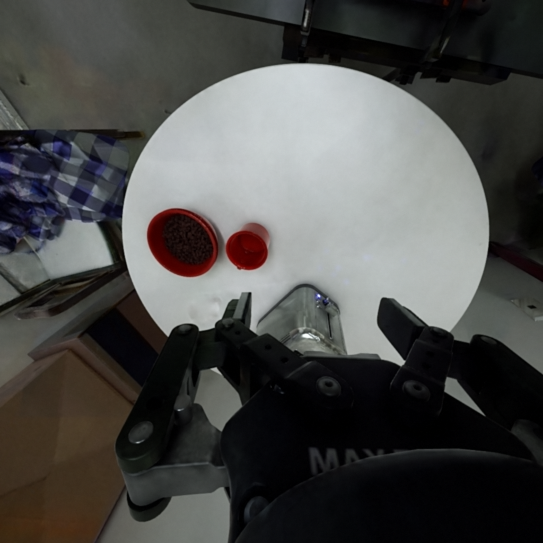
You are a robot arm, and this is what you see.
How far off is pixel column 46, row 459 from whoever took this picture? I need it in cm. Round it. Approximately 71 cm.
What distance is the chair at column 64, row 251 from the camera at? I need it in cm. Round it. I'd estimate 90 cm.
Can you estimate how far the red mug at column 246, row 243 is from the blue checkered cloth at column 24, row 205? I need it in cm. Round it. About 83 cm, straight-line.
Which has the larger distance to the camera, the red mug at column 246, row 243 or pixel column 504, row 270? Pixel column 504, row 270 lies farther out.
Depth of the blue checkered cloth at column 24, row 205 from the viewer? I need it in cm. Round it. The depth is 79 cm.
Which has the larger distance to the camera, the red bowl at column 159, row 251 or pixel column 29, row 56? Pixel column 29, row 56 is deeper.
